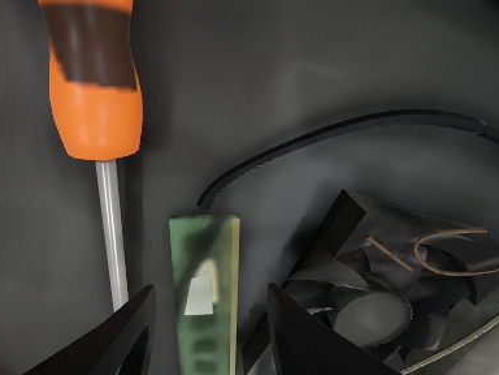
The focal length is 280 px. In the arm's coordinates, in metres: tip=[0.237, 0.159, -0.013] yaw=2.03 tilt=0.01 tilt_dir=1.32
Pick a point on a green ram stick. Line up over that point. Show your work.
Green ram stick: at (212, 354)
Going straight down, the gripper lands at: (211, 271)
Gap right in the image ≈ 0.000 m
Gap up in the image ≈ -0.054 m
Image right, in the arm's axes = (cos(yaw), sin(yaw)) = (cos(2.03), sin(2.03)) = (-0.443, 0.896)
Image up, in the arm's axes = (-sin(yaw), cos(yaw)) = (-0.896, -0.443)
Move = gap right * image right + gap up * image up = 0.000 * (-0.443, 0.896) + (-0.054) * (-0.896, -0.443) = (0.048, 0.024) m
Target = tip + move = (0.237, 0.159) + (0.048, 0.024) = (0.285, 0.183) m
Length of the move = sqrt(0.048^2 + 0.024^2) = 0.054 m
Lined up before moving (within 0.02 m)? 0.054 >= 0.02, so no
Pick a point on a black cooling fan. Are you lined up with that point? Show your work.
Black cooling fan: at (382, 255)
Going straight down, the gripper lands at: (211, 271)
Gap right in the image ≈ 0.072 m
Gap up in the image ≈ 0.012 m
Image right, in the arm's axes = (cos(yaw), sin(yaw)) = (cos(2.03), sin(2.03)) = (-0.443, 0.896)
Image up, in the arm's axes = (-sin(yaw), cos(yaw)) = (-0.896, -0.443)
Move = gap right * image right + gap up * image up = 0.072 * (-0.443, 0.896) + 0.012 * (-0.896, -0.443) = (-0.043, 0.059) m
Target = tip + move = (0.237, 0.159) + (-0.043, 0.059) = (0.194, 0.218) m
Length of the move = sqrt((-0.043)^2 + 0.059^2) = 0.073 m
Lined up (within 0.02 m)? 0.073 >= 0.02, so no
